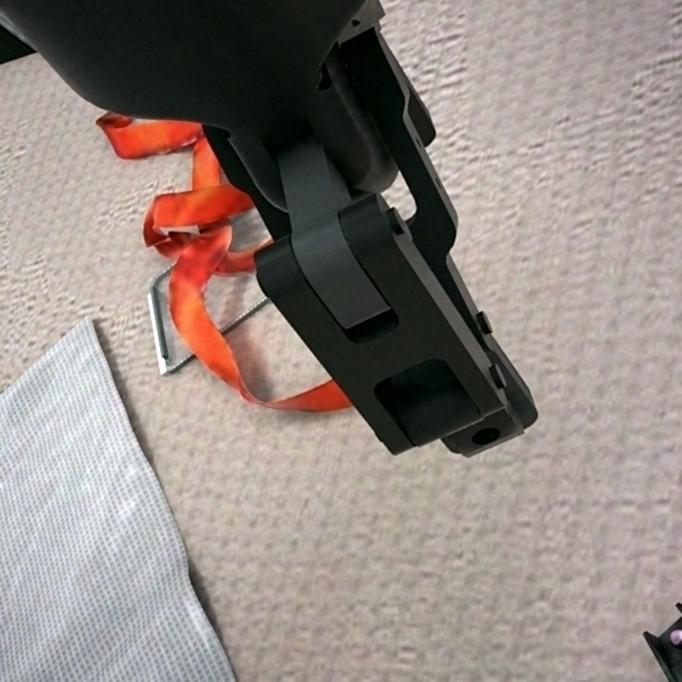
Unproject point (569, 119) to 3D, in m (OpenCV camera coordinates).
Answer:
(0.082, -0.079, 0.548)

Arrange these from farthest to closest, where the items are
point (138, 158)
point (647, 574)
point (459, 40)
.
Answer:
point (138, 158) → point (459, 40) → point (647, 574)

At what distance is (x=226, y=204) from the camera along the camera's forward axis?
623 mm

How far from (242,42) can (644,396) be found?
0.813 feet

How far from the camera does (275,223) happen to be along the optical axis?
306 millimetres

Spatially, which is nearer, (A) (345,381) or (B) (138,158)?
(A) (345,381)

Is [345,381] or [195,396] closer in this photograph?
[345,381]

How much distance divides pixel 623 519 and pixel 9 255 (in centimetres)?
40.6

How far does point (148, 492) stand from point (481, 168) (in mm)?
179

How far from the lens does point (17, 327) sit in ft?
2.37

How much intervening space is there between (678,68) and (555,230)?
0.07 m

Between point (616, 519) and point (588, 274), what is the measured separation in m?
0.09

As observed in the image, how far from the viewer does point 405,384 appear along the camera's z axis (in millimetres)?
300

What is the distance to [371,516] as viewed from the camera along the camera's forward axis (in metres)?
0.52

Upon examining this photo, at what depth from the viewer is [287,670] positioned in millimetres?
512

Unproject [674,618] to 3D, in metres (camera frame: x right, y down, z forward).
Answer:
(0.093, 0.077, 0.427)

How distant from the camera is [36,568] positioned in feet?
2.03

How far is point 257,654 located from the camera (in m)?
0.52

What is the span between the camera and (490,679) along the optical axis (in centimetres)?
45.7

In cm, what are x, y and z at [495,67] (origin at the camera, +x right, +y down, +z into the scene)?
(5.9, -10.5, 58.8)

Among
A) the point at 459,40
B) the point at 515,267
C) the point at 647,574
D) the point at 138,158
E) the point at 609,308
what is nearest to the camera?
the point at 647,574

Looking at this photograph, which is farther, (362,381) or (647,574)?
(647,574)

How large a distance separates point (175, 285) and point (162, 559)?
11.2 cm
